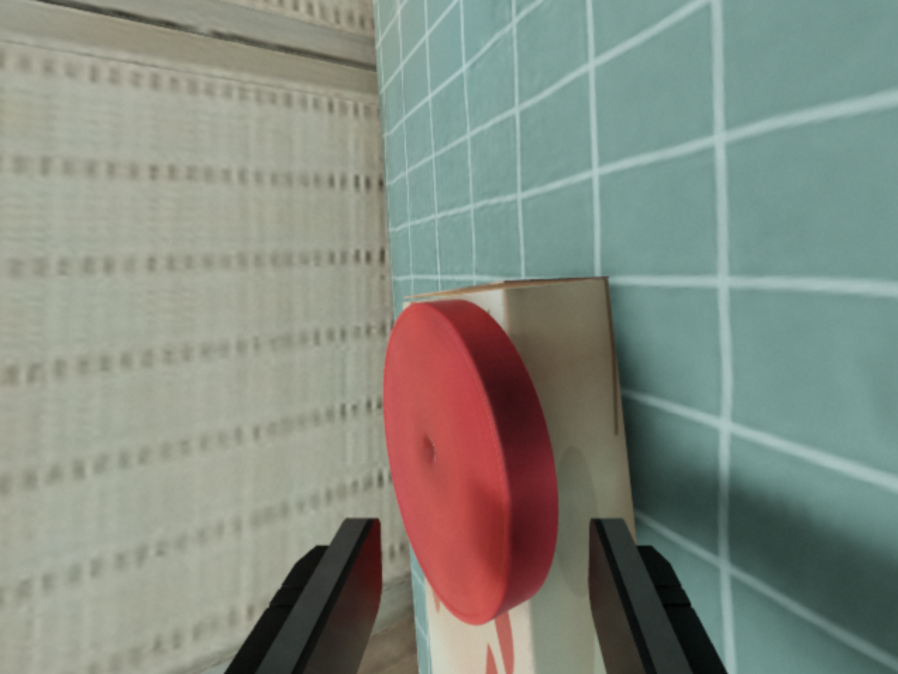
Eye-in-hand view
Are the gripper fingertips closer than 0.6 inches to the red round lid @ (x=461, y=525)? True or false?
false

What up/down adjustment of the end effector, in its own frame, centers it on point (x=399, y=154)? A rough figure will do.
13 centimetres up

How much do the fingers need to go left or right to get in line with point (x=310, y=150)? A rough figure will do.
16 centimetres left

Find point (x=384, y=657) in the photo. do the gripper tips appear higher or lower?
higher

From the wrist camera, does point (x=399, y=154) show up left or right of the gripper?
left

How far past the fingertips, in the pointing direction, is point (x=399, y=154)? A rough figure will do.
25 centimetres

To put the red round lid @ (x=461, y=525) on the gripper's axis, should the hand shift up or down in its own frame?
down

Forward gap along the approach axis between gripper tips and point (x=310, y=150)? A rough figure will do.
28 centimetres

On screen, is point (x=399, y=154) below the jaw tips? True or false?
false

